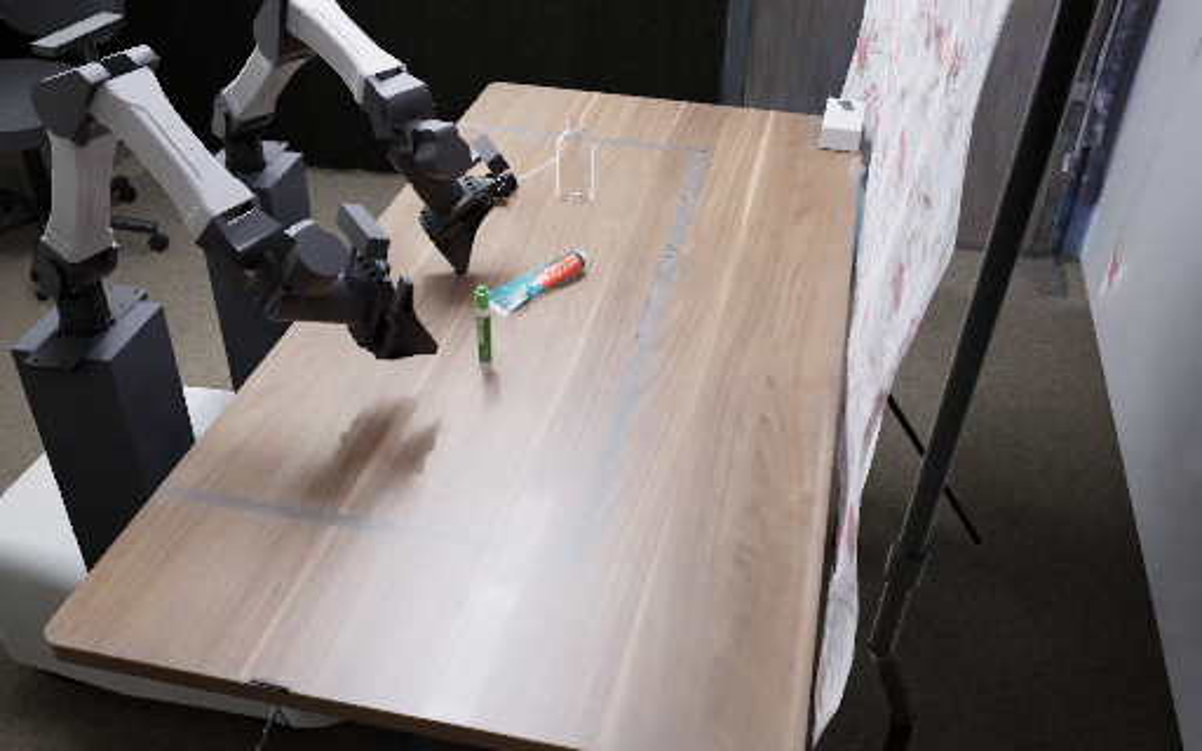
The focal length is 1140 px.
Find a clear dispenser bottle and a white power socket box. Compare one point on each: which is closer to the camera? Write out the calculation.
Clear dispenser bottle: pixel (574, 149), depth ≈ 176.3 cm
White power socket box: pixel (834, 130), depth ≈ 199.2 cm
Depths: 176.3 < 199.2
Answer: clear dispenser bottle
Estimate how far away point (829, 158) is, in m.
1.99
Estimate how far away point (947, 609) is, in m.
2.29
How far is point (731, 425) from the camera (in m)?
1.37
